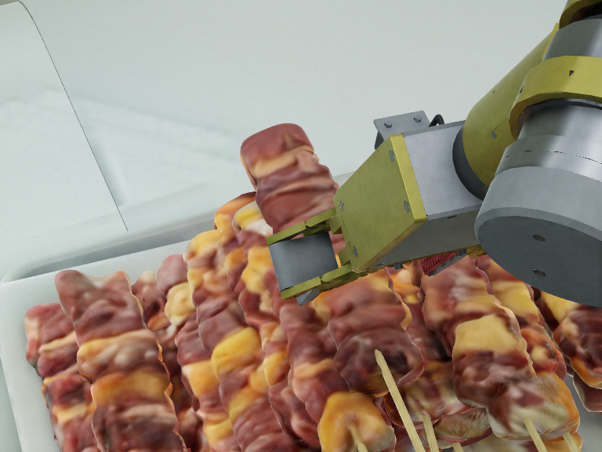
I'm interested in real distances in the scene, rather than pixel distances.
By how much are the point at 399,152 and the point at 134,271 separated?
44.1 cm

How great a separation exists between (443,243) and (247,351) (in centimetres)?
23.3

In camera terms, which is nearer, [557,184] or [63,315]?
[557,184]

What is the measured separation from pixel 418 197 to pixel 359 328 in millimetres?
233

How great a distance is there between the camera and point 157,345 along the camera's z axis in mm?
972

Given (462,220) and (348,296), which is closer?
(462,220)

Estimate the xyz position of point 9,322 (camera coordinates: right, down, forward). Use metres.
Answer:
(-0.196, 0.065, 1.029)

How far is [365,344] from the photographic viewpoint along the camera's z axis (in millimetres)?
861

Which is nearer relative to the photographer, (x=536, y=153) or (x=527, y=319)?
(x=536, y=153)

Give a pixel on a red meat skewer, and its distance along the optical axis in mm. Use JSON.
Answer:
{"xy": [122, 392], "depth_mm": 937}

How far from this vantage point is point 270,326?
91.5cm

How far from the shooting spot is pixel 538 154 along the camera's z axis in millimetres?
484

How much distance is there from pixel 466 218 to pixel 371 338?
20.7 centimetres

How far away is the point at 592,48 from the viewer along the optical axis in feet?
1.626

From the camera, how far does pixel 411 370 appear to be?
85.3 cm

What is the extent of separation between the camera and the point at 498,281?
92.2 cm

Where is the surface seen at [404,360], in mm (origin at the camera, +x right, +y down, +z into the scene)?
(58, 75, 854)

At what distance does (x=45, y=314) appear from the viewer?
1.016 meters
